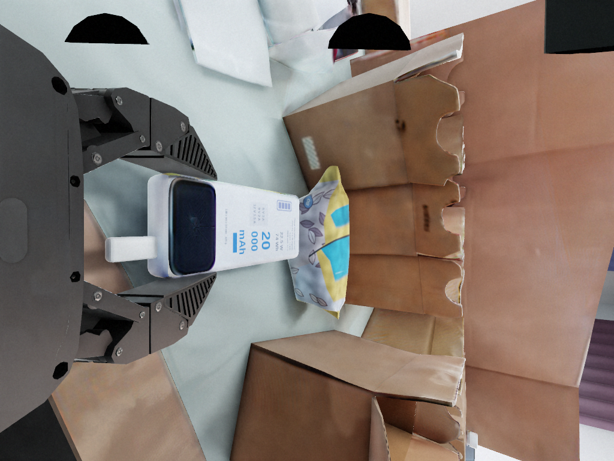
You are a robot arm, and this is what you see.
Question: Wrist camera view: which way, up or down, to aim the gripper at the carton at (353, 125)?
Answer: up

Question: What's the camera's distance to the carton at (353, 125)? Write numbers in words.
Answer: thirty centimetres

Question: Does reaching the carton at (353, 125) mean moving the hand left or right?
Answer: right

